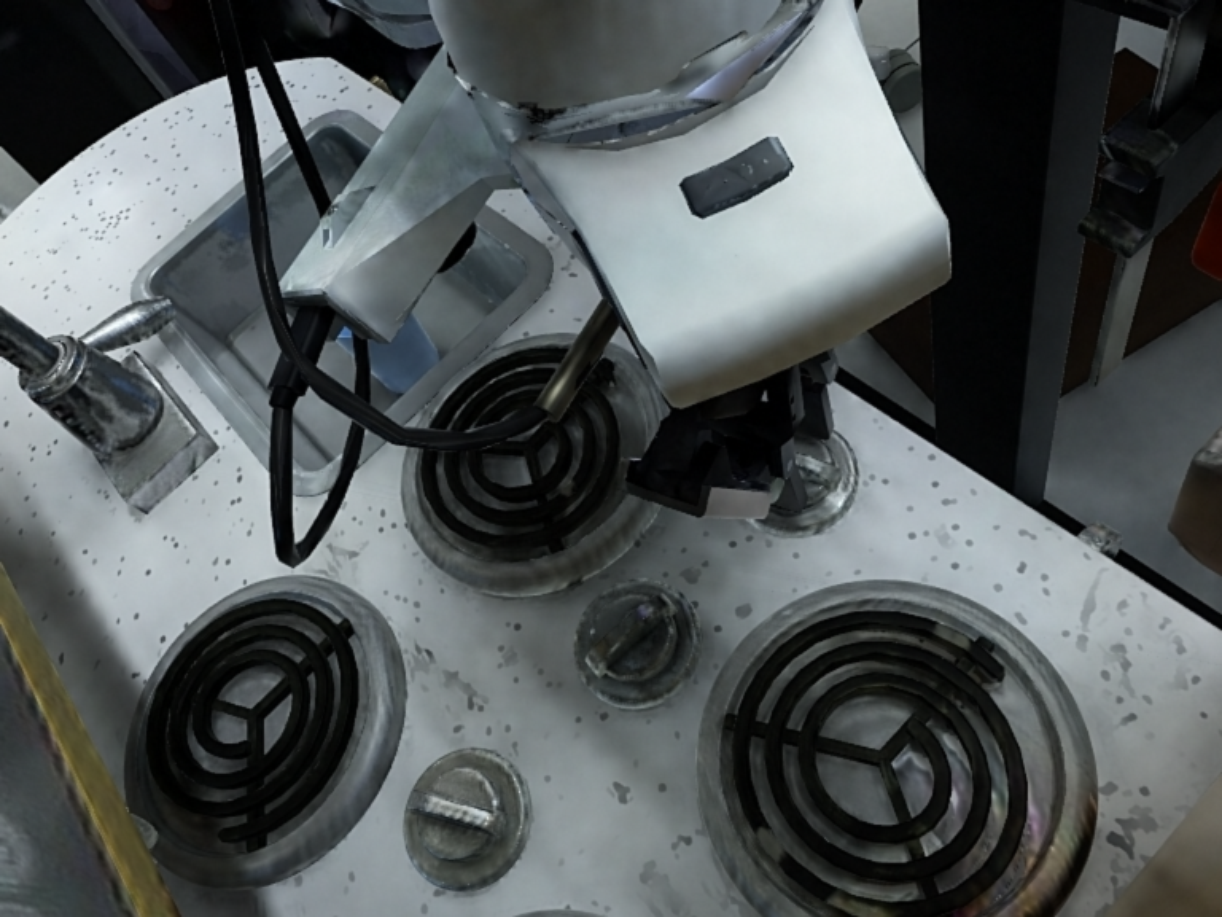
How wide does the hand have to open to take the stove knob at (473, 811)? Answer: 35 millimeters.
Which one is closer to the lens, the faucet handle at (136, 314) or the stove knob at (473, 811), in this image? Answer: The stove knob.
